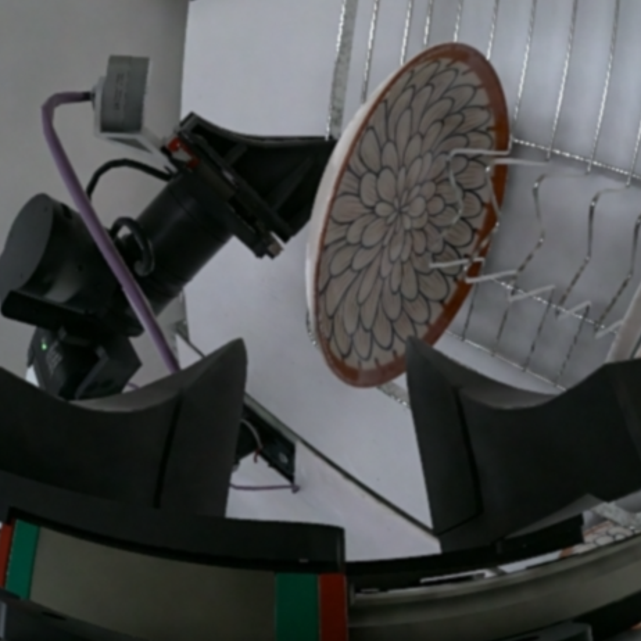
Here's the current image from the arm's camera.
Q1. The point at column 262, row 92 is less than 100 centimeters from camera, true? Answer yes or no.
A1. Yes.

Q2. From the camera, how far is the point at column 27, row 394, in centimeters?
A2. 4.1 centimeters.

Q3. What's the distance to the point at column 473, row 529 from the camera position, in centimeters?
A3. 7.9 centimeters.

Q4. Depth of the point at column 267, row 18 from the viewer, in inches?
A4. 15.8 inches.

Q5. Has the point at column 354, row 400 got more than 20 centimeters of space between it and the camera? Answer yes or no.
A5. Yes.

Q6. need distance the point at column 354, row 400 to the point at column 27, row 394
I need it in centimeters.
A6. 47.9 centimeters.

